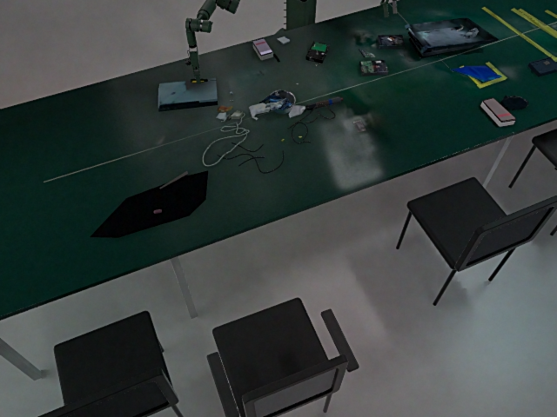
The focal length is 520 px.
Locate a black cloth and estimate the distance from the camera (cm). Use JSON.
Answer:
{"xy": [184, 198], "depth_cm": 239.8}

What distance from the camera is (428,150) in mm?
2573

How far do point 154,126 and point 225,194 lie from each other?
58.9cm

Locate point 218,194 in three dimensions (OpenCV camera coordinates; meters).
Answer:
(-0.284, -0.067, 2.421)

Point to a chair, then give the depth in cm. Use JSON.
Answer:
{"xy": [459, 241], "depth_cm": 259.4}

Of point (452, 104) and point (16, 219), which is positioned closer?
point (16, 219)

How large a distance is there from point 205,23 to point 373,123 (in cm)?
97.6

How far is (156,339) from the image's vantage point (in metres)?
2.31

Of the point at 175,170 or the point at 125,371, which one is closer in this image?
the point at 125,371

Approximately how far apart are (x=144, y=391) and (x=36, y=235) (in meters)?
0.88

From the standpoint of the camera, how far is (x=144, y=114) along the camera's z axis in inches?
107.18

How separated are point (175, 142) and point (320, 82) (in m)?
0.87

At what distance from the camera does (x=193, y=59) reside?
2.60 m

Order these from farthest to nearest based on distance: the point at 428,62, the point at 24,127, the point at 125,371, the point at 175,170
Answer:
the point at 428,62 > the point at 24,127 > the point at 175,170 > the point at 125,371

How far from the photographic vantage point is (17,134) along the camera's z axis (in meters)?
2.64

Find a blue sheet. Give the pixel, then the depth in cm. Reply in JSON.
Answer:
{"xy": [477, 70], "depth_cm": 289.6}

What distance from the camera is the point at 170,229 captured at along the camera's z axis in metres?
2.31

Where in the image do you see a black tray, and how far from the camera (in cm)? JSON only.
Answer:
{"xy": [440, 41], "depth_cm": 295.7}

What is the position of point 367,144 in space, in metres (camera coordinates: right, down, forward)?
(0.449, -0.322, 2.597)

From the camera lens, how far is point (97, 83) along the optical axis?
2.86 metres

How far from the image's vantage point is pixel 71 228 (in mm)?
2312

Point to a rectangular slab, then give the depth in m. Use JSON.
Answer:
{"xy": [497, 111], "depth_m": 2.673}
